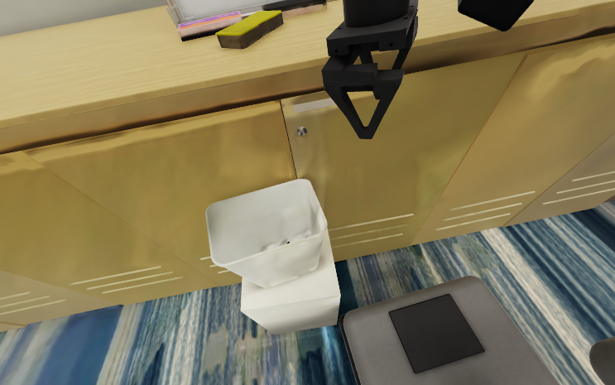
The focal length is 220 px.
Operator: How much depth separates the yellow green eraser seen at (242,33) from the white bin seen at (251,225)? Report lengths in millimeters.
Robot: roughly 188 millimetres
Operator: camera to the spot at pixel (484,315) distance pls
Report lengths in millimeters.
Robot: roughly 640 millimetres
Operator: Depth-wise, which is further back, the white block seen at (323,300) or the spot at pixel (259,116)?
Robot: the white block seen at (323,300)
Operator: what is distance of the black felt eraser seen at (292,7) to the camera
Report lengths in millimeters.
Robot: roughly 446 millimetres
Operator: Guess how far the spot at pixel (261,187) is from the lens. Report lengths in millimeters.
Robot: roughly 509 millimetres
